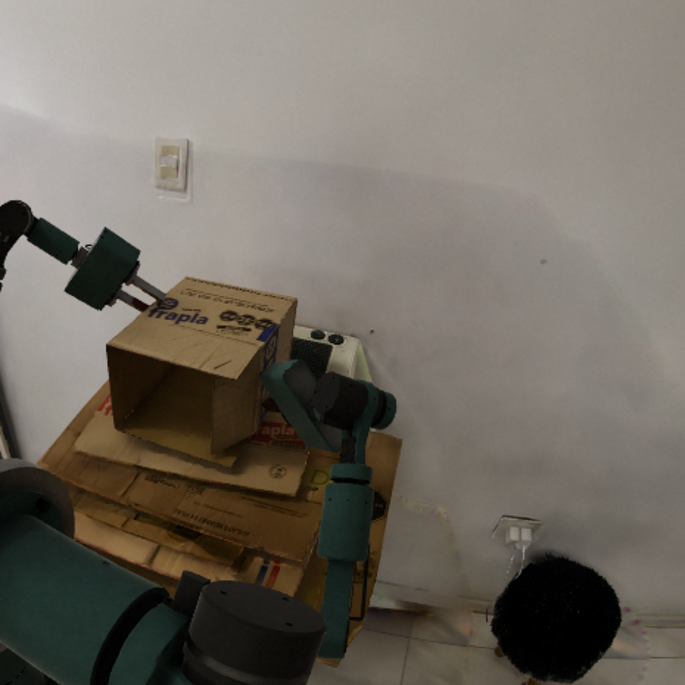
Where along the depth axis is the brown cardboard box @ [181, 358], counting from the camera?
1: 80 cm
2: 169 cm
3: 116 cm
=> 1
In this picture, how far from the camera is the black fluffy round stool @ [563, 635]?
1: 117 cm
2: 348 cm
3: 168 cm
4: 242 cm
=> 1
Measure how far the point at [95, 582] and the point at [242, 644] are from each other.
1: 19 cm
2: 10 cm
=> 2
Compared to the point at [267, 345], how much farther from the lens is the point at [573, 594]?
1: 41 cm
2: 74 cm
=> 1
